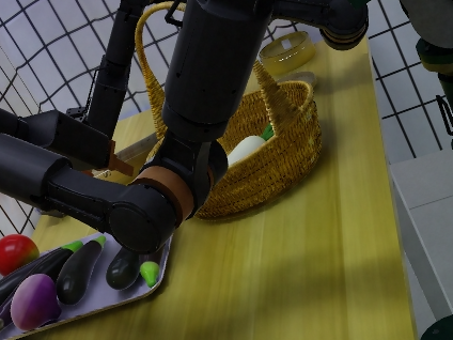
Would you mind estimating how wide the purple onion is?
1. 0.10 m
2. 0.06 m
2
From this photo, how wide is the dark eggplant located at (x=79, y=262)?
1. 0.02 m
2. 0.04 m
3. 0.08 m
4. 0.01 m
2
I'd like to know the distance between the dark eggplant located at (x=79, y=262) and the round gold tin located at (x=283, y=61).
1. 0.27 m
2. 0.58 m
3. 0.12 m
4. 0.06 m
2
What's farther from the viewpoint: the round gold tin located at (x=283, y=61) or the purple onion?
1. the round gold tin
2. the purple onion
1
